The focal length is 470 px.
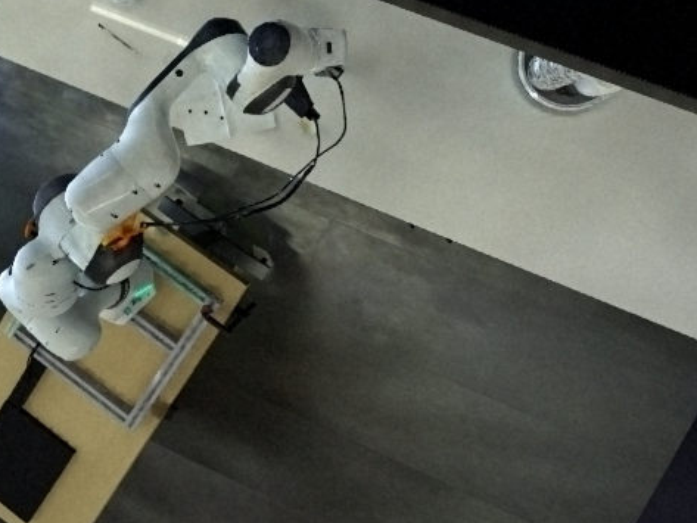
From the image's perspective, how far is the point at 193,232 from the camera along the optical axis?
2006 mm

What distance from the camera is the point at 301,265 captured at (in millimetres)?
2123

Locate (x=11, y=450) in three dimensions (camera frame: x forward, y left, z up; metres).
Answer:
(1.545, 1.086, -0.595)

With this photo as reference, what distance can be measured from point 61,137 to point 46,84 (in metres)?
0.253

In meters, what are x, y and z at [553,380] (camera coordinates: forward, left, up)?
(2.144, -0.860, -0.488)

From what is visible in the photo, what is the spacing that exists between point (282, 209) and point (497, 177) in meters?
1.145

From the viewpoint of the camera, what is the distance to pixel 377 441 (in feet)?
7.510

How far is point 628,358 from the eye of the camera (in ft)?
6.863

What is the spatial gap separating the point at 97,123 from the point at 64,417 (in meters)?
1.267

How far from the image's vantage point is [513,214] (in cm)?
114.5

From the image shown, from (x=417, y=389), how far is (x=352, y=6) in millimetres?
1664

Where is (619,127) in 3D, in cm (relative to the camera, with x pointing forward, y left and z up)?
(107.7, -61.3, 30.9)

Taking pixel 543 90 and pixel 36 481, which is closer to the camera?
pixel 543 90

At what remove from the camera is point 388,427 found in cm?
226.9

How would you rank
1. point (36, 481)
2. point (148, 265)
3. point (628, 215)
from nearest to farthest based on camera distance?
point (628, 215), point (148, 265), point (36, 481)

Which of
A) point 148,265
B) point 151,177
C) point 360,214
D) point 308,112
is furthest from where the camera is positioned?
point 360,214

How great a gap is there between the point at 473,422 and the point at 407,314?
1.828 ft

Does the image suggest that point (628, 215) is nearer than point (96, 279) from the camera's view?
No

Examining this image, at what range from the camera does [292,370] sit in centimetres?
224.7

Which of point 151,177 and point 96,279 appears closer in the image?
point 151,177

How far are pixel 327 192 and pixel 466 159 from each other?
0.985 meters

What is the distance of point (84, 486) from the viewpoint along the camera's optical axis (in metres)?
1.572

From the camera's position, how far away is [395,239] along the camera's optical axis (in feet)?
6.745
